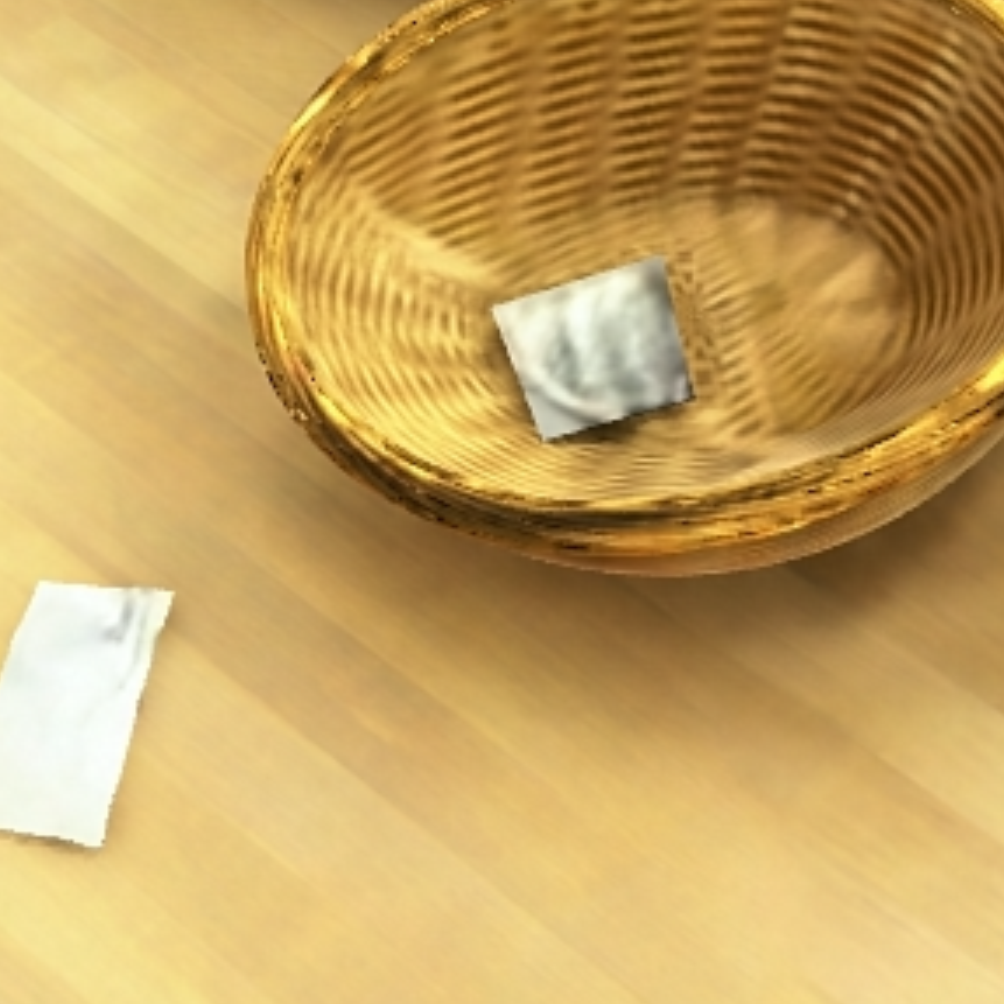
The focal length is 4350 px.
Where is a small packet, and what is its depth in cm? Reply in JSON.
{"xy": [631, 348], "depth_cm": 98.6}
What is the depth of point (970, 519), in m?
0.985
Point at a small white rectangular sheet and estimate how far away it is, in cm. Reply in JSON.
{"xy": [36, 788], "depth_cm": 95.4}
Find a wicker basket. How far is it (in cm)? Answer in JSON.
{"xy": [711, 117], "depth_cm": 102.6}
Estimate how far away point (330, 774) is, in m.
0.952
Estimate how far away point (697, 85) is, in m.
1.027
